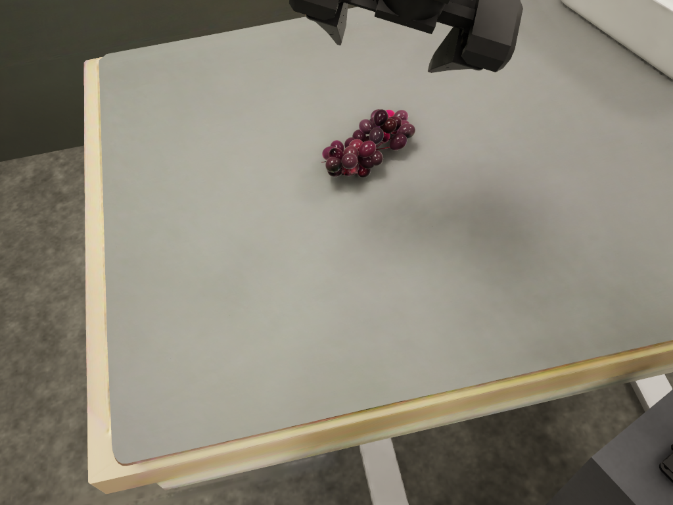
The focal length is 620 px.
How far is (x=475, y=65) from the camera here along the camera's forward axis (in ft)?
1.694

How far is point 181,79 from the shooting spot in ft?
2.813

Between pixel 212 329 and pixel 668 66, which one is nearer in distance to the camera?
pixel 212 329

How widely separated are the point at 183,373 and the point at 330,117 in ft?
1.236

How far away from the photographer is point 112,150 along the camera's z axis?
2.590 ft

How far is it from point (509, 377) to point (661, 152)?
0.353 m

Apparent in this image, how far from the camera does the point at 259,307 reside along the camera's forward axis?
0.645 meters

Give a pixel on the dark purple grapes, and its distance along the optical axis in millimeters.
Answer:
[381,119], 717 millimeters

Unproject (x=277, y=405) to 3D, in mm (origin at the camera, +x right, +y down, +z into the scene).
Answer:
(-56, 145, 584)

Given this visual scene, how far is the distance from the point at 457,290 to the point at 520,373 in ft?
0.345

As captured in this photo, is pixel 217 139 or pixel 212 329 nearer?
pixel 212 329

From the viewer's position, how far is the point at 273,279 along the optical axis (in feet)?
2.176

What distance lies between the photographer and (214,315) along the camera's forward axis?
64.3 centimetres

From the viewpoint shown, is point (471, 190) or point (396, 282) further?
point (471, 190)

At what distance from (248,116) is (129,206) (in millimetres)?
195

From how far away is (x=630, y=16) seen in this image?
79.2 centimetres

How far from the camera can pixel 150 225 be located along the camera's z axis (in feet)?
2.349

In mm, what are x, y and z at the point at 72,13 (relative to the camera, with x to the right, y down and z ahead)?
(-662, -599, 1548)
